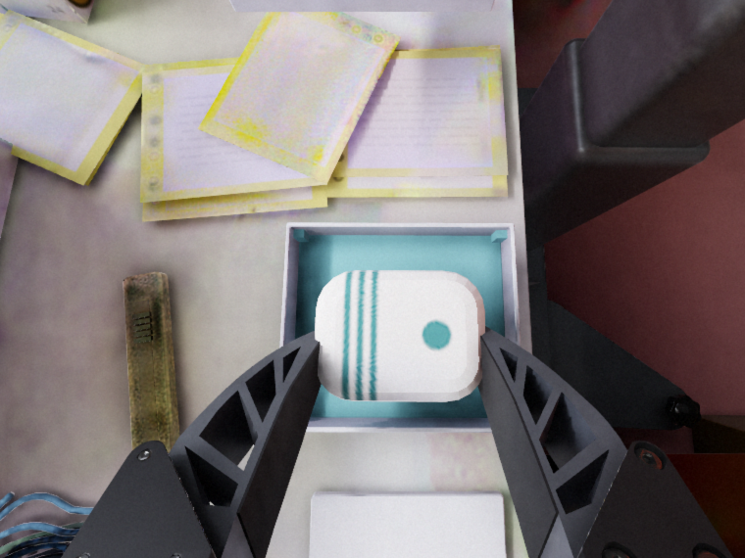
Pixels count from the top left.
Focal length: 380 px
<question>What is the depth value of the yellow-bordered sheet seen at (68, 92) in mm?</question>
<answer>The estimated depth of the yellow-bordered sheet seen at (68, 92) from the camera is 214mm.</answer>
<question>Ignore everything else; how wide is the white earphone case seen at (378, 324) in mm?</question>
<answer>For the white earphone case seen at (378, 324), the width is 56mm.</answer>
